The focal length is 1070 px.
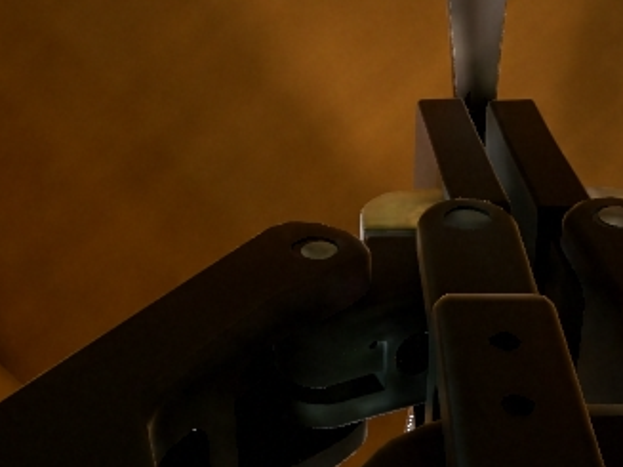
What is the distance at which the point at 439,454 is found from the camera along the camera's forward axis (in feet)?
0.31

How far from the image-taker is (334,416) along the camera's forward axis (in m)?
0.12

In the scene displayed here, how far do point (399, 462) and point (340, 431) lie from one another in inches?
1.32

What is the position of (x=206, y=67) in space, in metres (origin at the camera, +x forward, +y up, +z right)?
(0.287, 0.045, -0.028)

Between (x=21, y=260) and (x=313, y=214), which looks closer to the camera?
(x=21, y=260)

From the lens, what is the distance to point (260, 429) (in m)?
0.13

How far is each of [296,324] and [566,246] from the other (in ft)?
0.11

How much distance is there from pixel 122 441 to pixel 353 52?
221 millimetres

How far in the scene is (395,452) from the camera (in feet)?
0.31

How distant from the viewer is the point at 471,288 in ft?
0.37

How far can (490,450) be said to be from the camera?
0.08 meters

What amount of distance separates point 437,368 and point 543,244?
41mm

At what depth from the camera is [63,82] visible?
10.83 inches

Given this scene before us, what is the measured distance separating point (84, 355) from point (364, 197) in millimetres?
216

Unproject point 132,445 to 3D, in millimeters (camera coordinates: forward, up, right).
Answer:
(91, -18, -15)

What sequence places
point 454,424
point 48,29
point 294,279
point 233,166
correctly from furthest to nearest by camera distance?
point 233,166
point 48,29
point 294,279
point 454,424

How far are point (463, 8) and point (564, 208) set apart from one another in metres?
0.04

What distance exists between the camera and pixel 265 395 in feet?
0.43

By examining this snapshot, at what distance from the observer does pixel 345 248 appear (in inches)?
4.67

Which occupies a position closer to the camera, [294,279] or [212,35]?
[294,279]

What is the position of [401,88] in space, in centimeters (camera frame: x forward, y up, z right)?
(30.7, 4.2, 2.6)

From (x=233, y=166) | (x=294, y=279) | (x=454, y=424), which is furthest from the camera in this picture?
(x=233, y=166)

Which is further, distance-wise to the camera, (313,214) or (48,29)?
(313,214)
